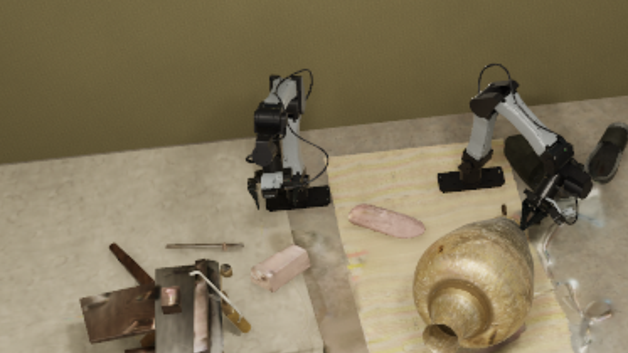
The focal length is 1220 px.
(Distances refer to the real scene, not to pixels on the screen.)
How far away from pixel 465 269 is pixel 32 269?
1.344 metres

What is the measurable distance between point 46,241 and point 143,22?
741 millimetres

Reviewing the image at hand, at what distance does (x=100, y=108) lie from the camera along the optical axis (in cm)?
382.5

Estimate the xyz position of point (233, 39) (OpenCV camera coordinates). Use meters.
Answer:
(-0.241, -0.409, 3.656)

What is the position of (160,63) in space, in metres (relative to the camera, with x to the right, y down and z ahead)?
(-0.464, -0.344, 3.704)

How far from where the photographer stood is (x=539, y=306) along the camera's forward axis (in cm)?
341.9

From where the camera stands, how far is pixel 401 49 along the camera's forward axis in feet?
12.245

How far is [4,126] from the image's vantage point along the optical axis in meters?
3.855

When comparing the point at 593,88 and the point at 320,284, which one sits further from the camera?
the point at 593,88

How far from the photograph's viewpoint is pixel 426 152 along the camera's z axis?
3.850 metres

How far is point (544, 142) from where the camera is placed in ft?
10.920

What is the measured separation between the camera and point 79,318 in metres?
3.523

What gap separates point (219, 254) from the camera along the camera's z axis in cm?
364.1

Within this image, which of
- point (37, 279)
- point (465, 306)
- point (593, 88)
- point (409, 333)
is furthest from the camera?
point (593, 88)

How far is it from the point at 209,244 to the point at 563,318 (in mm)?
1055

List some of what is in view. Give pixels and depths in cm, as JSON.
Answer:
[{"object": "rectangular block", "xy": [285, 271], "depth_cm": 352.0}, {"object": "golden vase", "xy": [468, 266], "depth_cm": 313.4}, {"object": "dark slipper", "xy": [608, 162], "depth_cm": 373.2}]

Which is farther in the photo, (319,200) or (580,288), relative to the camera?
(319,200)

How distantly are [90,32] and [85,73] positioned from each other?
0.532ft
